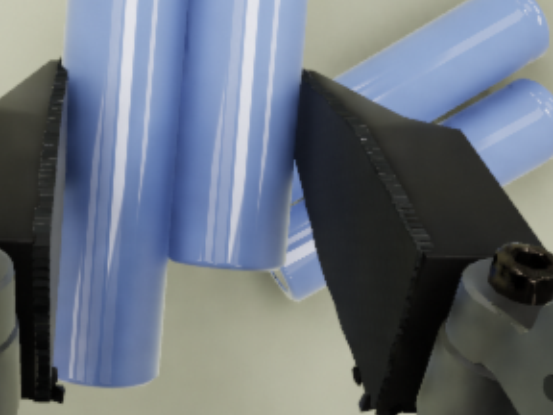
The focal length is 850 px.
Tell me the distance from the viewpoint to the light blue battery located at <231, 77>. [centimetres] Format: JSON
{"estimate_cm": 11.9}

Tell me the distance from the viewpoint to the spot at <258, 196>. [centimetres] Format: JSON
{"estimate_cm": 12.1}

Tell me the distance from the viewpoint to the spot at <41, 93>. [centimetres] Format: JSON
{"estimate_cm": 10.5}

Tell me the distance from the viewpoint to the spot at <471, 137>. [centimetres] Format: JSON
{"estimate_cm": 18.2}

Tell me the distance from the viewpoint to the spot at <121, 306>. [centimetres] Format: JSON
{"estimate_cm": 11.7}

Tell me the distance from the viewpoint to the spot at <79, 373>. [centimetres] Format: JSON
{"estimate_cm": 11.6}

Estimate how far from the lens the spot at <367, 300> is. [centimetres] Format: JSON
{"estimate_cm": 9.5}

